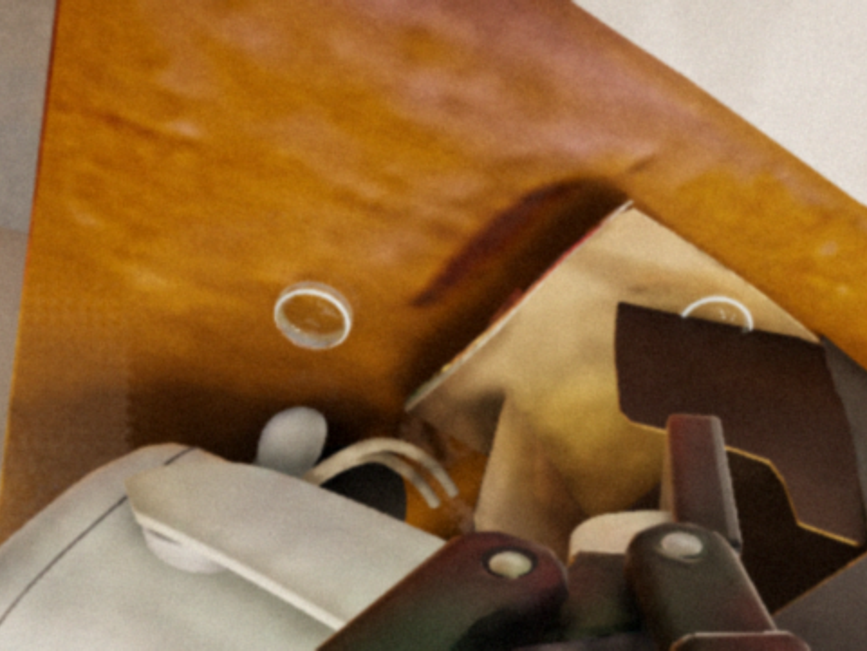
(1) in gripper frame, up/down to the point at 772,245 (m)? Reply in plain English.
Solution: Just 0.01 metres up.
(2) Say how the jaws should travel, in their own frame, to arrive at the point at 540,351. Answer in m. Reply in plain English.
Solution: The gripper should go 0.05 metres left, 0.02 metres down and 0.10 metres forward.
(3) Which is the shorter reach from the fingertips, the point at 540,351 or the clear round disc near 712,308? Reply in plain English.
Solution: The clear round disc near 712,308 is nearest.
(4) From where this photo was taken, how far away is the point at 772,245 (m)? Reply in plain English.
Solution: Roughly 0.26 metres.
